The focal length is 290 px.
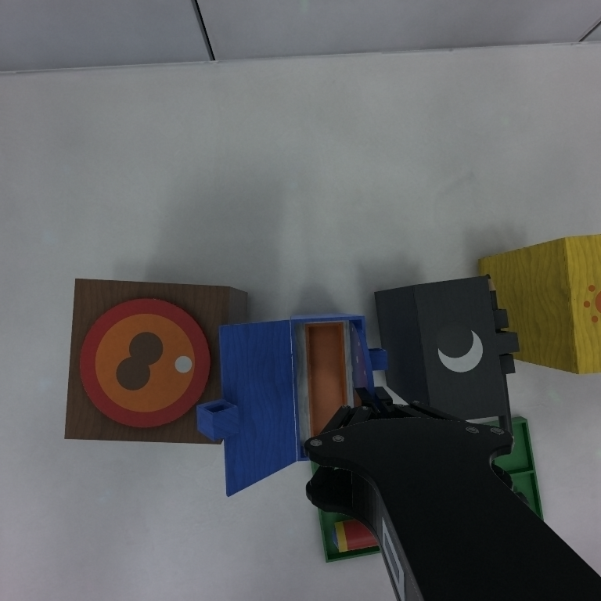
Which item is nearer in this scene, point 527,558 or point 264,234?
point 527,558

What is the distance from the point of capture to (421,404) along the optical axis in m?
0.164

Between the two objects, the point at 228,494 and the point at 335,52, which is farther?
the point at 335,52

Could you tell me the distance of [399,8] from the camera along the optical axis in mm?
275

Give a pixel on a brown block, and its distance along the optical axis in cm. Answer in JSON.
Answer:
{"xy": [89, 421], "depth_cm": 21.0}

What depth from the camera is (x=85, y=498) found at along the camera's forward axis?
0.973ft

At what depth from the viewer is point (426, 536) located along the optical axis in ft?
0.260

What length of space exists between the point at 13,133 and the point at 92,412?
0.308 metres

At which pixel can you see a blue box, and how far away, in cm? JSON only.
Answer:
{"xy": [317, 340], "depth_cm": 23.5}

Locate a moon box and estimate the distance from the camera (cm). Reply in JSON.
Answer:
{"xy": [443, 332], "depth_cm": 20.9}

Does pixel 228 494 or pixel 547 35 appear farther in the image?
pixel 547 35

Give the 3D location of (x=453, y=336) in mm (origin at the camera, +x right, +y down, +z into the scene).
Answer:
(110, 26, 209)

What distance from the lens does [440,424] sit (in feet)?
0.446

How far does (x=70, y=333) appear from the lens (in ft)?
0.983

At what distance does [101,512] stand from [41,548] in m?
0.068

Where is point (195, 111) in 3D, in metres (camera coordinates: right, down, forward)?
(-0.112, -0.201, 0.309)

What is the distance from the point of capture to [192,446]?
30.1cm

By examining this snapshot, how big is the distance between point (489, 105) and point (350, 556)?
50.0cm

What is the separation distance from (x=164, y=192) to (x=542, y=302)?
0.366 metres

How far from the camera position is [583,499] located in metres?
0.313
